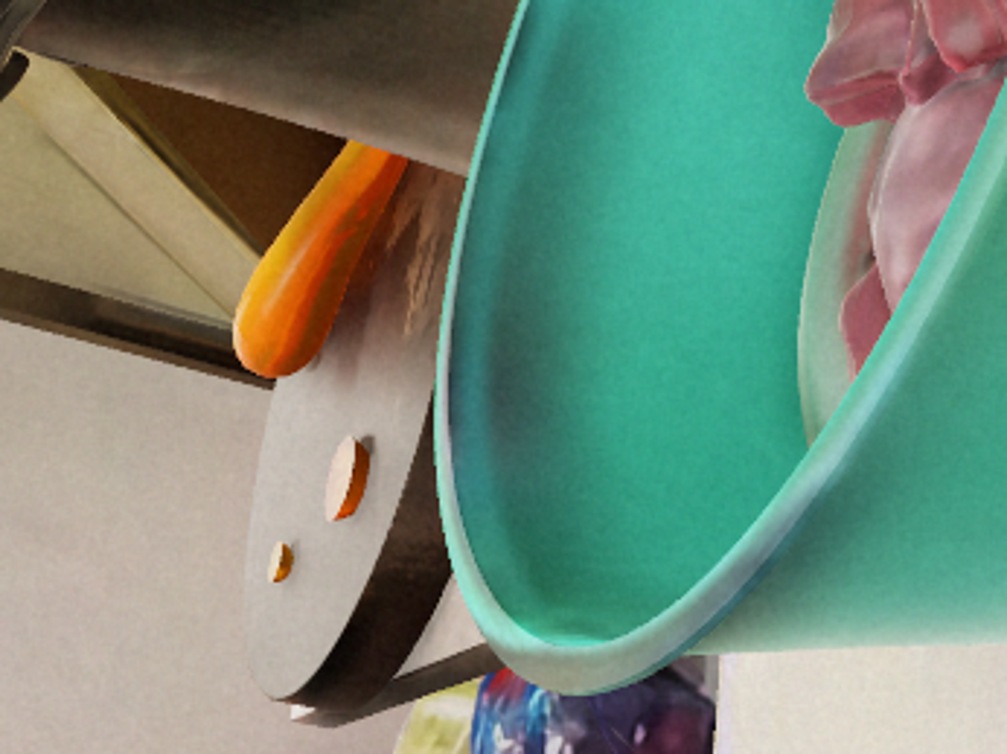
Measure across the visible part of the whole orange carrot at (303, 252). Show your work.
Physical span ≈ 4.4 cm
Opposite edges: (276, 240), (348, 273)
Span in the image = √((348 − 276)² + (273 − 240)²) = 79 px
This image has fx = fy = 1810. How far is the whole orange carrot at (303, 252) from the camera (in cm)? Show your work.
Depth = focal length × physical span ÷ span in the image = 1810 × 4.4 ÷ 79 = 100.8 cm
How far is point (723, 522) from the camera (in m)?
0.364
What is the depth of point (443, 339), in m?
0.389
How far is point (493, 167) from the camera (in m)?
0.396
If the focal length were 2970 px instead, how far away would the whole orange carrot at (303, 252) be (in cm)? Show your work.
Depth = focal length × physical span ÷ span in the image = 2970 × 4.4 ÷ 79 = 165.4 cm
